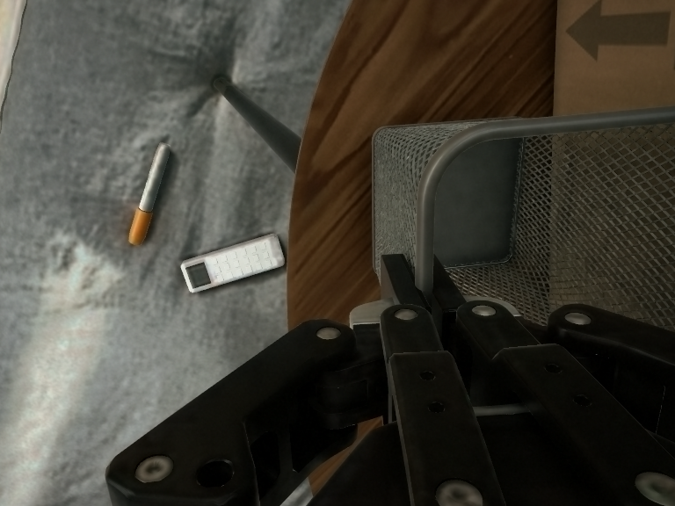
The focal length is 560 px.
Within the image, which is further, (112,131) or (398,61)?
(112,131)

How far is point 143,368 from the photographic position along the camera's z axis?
81.4cm

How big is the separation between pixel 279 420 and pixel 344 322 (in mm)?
188

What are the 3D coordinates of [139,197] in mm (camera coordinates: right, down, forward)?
(-262, -74, 728)

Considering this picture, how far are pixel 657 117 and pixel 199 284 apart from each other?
0.69 metres

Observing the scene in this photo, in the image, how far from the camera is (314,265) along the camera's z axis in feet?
0.91

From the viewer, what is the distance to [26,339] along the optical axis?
0.77m

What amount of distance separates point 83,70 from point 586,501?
0.71 m

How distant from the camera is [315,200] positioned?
267 mm

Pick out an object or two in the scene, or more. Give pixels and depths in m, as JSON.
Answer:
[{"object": "grey mesh basket", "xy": [422, 197], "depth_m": 0.137}]

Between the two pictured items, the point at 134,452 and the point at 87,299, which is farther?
the point at 87,299

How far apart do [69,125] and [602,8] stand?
0.63 m

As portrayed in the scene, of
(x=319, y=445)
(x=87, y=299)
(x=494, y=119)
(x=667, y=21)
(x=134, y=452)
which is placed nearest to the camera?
(x=134, y=452)

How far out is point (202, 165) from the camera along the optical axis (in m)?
0.72

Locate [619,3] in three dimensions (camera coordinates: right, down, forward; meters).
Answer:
(0.103, -0.092, 0.215)

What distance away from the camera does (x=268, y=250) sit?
2.515 feet

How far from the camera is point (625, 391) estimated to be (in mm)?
124

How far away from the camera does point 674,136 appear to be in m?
0.18
